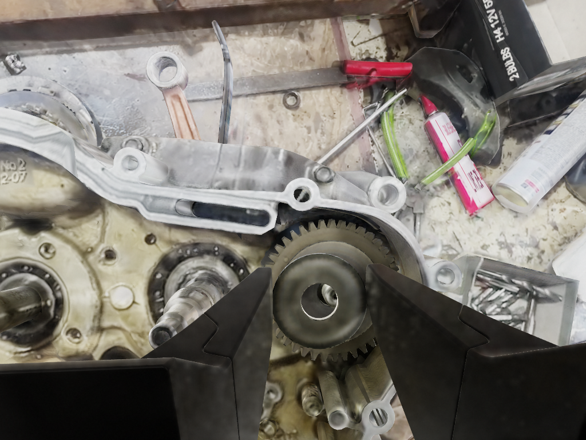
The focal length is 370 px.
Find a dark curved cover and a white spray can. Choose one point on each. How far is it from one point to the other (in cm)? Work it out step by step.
Dark curved cover: pixel (440, 67), depth ≈ 35.1 cm
White spray can: pixel (527, 181), depth ≈ 35.1 cm
Gap in the image plane ≈ 13.7 cm
Depth gap = 35.1 - 35.1 = 0.0 cm
Straight-line distance = √(gap in the image plane² + depth gap²) = √(13.7² + 0.0²) = 13.7 cm
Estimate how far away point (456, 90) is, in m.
0.349
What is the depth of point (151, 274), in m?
0.165
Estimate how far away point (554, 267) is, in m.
0.373
